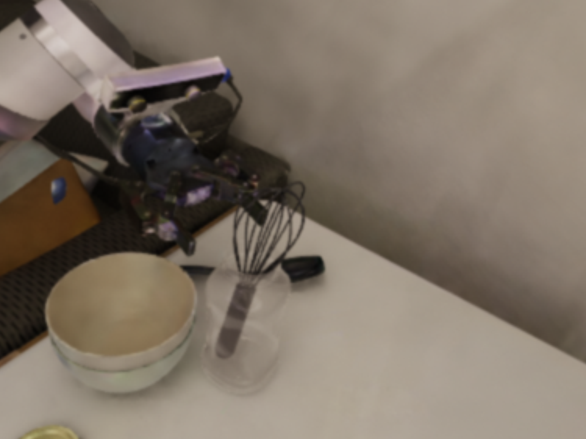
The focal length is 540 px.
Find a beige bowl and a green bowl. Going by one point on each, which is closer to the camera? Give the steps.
Beige bowl: pixel (117, 305), depth ~ 62.7 cm
Green bowl: pixel (152, 371), depth ~ 53.3 cm
Comparison: 53.3 < 62.7
Answer: green bowl
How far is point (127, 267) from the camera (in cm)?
62.2
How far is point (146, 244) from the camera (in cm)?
85.6
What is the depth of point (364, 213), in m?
1.08
